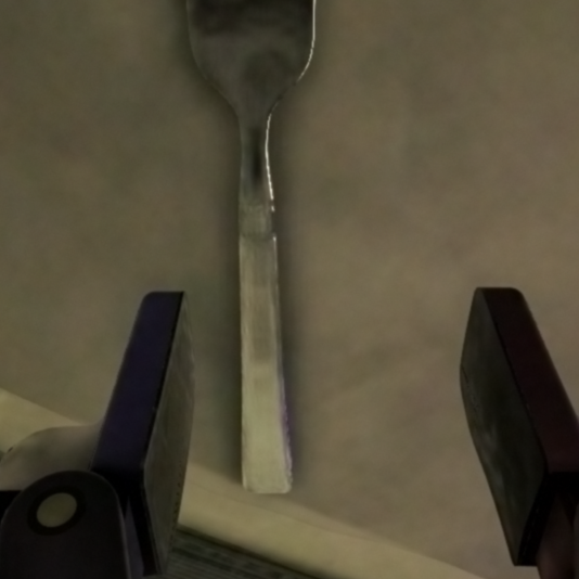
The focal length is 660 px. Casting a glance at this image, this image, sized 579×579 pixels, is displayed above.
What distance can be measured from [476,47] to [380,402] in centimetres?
10.4

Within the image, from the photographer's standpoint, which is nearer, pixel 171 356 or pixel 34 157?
pixel 171 356

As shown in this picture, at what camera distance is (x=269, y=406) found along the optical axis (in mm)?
186

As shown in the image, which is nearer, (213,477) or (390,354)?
(390,354)

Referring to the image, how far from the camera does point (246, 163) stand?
140 mm

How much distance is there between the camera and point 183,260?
165 millimetres

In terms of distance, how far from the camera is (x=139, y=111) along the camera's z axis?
0.466 ft

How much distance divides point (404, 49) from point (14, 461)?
0.105 meters

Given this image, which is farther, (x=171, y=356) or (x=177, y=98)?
(x=177, y=98)

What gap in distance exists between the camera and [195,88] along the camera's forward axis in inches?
5.47

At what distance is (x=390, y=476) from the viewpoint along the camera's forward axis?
21.6cm

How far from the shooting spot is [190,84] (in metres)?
0.138

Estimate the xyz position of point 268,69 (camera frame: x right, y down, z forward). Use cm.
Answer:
(-0.4, -4.5, 13.3)

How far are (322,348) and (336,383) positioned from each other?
1.4 centimetres

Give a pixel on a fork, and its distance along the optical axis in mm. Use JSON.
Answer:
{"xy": [224, 14], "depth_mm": 128}

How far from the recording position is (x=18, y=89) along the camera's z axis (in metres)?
0.139

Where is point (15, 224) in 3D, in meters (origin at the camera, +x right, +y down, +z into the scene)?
(-0.066, -0.016, 0.159)

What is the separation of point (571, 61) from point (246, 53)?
68 millimetres
